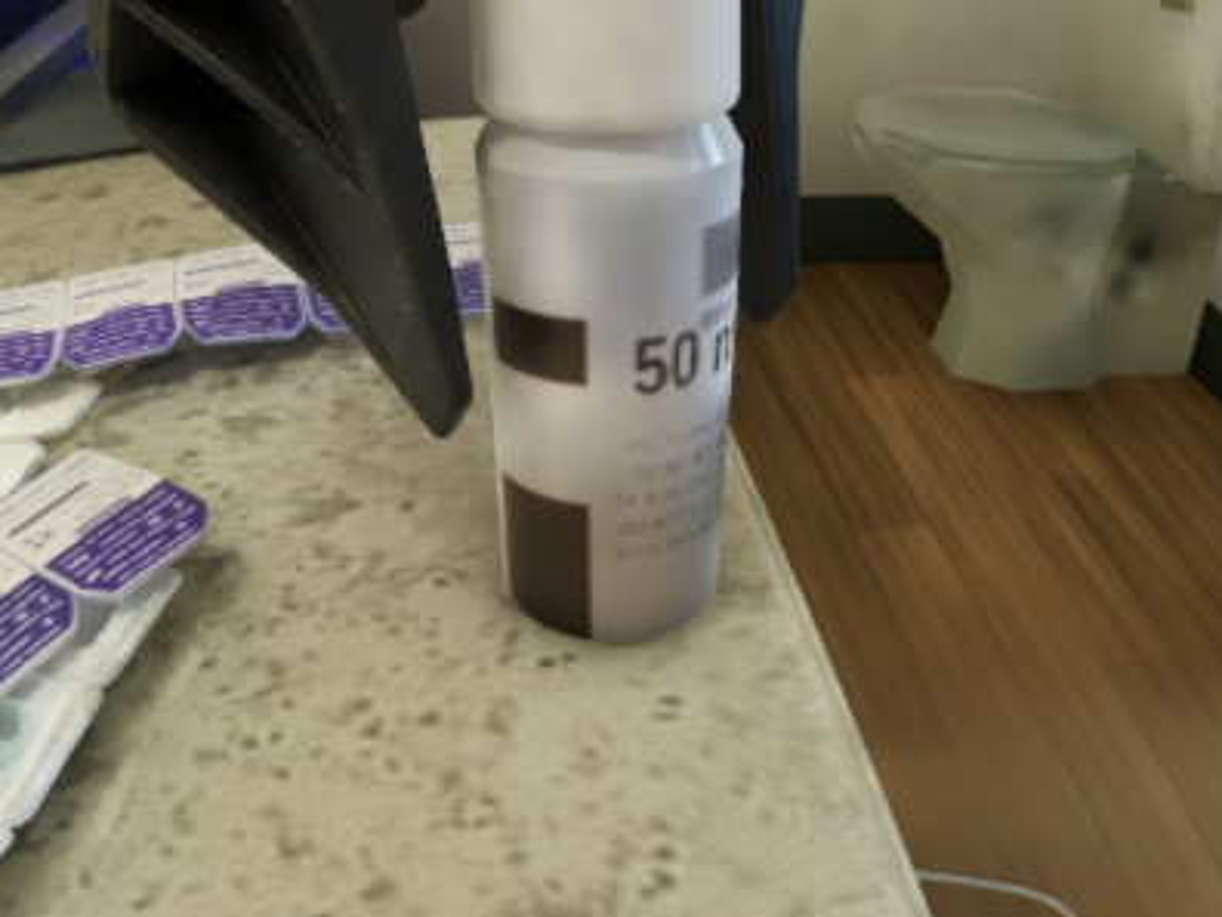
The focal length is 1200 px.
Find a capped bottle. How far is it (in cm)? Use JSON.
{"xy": [566, 254], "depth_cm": 15.2}
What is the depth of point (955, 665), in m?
1.48
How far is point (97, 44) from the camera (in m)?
0.16
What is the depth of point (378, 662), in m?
0.19
